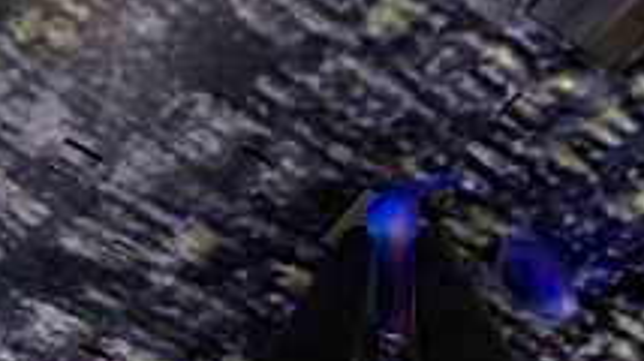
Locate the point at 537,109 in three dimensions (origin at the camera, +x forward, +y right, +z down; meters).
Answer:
(0.129, 0.025, -0.008)

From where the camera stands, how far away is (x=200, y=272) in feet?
0.494

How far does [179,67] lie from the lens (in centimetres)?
13.0

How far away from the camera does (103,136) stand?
137mm

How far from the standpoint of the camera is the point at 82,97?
0.134m

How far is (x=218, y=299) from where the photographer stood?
154 millimetres

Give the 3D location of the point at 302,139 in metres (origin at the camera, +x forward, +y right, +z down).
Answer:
(0.136, -0.002, -0.005)

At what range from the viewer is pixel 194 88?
0.433 ft

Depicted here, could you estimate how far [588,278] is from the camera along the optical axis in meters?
0.146

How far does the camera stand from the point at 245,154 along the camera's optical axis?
0.136 metres

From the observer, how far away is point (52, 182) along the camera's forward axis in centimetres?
14.3

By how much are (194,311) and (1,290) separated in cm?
2.6

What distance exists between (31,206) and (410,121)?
51mm

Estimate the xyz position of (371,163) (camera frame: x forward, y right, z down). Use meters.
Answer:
(0.137, 0.006, -0.002)
